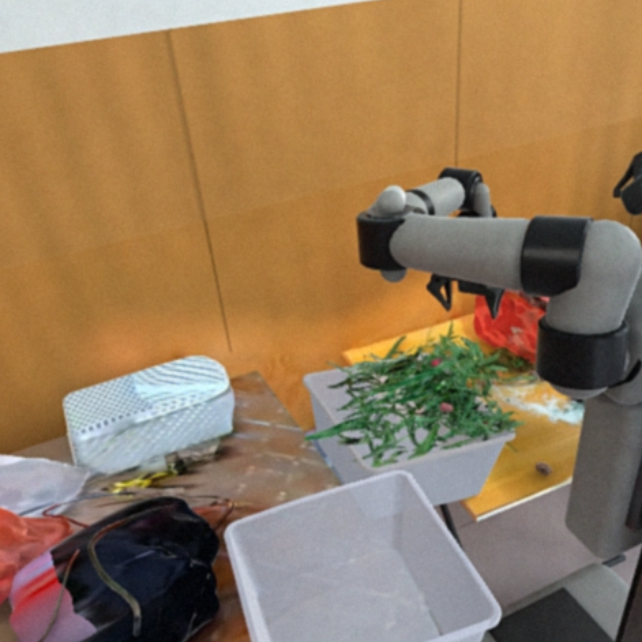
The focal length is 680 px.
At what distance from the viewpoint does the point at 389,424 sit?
112.7cm

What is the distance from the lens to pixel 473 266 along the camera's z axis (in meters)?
0.753

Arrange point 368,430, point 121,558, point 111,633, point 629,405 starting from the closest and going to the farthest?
point 629,405
point 111,633
point 121,558
point 368,430

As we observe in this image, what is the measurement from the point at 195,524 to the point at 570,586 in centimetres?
82.1

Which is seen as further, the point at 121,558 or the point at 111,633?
the point at 121,558

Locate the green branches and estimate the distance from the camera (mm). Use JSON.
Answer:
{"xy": [454, 398], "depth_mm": 1151}

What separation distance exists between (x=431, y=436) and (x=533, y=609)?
20.74 inches

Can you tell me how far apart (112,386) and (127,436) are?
0.430 ft

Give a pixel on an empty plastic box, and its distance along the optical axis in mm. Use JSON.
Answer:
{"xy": [338, 609], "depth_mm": 984}

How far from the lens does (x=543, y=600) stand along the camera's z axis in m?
1.343

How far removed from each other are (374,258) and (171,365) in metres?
0.710

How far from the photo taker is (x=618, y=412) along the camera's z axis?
81.2cm

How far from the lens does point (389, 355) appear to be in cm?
162.4

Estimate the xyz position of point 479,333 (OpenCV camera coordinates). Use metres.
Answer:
(0.382, 0.033, 1.620)

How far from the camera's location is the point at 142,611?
0.919 m

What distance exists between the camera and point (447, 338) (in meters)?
1.545

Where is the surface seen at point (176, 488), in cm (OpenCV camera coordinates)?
(-26.7, 31.3, 124.1)

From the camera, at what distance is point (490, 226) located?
74.6 centimetres

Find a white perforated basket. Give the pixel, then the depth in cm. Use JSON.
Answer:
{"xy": [128, 420], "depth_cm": 127.7}
